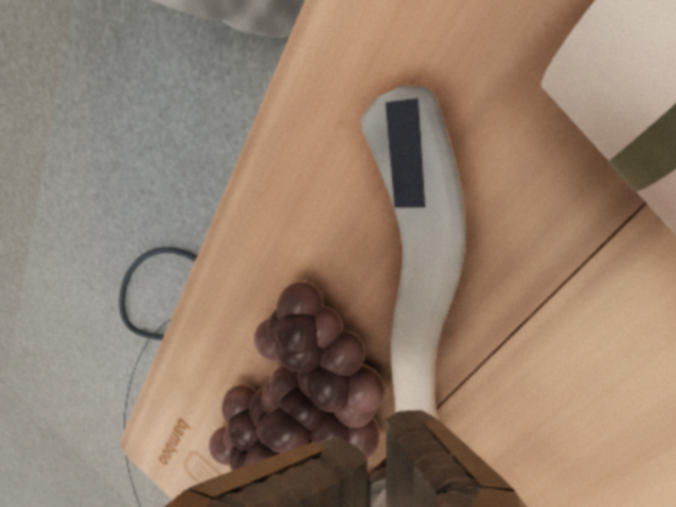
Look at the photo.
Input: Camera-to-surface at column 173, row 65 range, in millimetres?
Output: Approximately 759mm
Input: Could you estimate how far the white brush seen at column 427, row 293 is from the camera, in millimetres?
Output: Approximately 191mm
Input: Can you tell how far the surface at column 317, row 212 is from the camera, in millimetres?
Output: Approximately 217mm
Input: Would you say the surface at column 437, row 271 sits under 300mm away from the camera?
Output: Yep
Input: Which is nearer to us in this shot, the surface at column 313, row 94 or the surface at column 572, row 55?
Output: The surface at column 572, row 55
